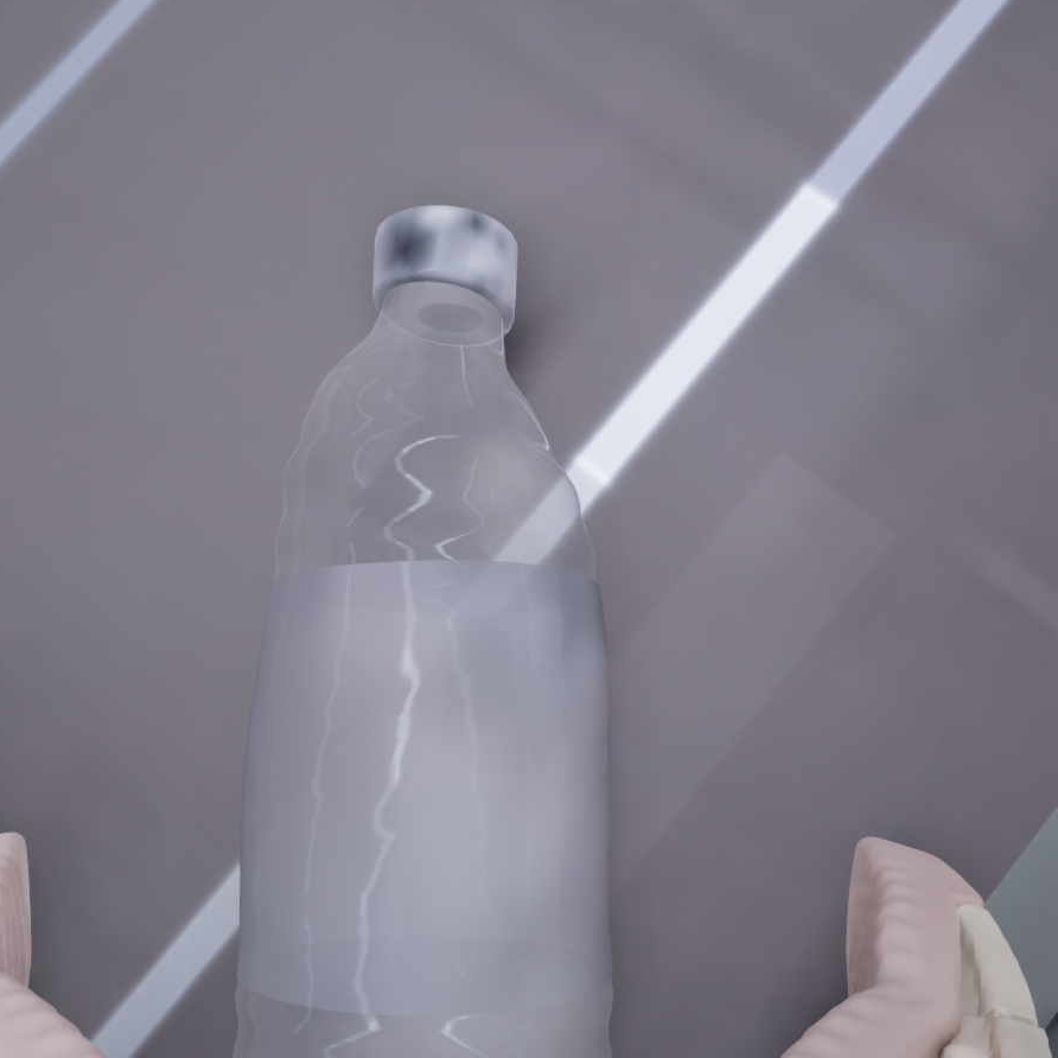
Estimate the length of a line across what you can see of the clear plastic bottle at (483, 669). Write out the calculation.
Actual size ≈ 6.1 cm
Opposite edges: (257, 669), (609, 669)
Apparent size = 609 − 257 = 352 px
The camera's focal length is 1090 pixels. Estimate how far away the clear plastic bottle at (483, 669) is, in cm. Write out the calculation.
Depth = focal length × actual size / apparent size = 1090 × 6.1 / 352 = 18.9 cm
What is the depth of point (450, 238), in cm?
21.2
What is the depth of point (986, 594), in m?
0.223
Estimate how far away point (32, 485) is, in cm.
26.4
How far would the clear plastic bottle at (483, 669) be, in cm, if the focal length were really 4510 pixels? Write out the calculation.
Depth = focal length × actual size / apparent size = 4510 × 6.1 / 352 = 78.2 cm
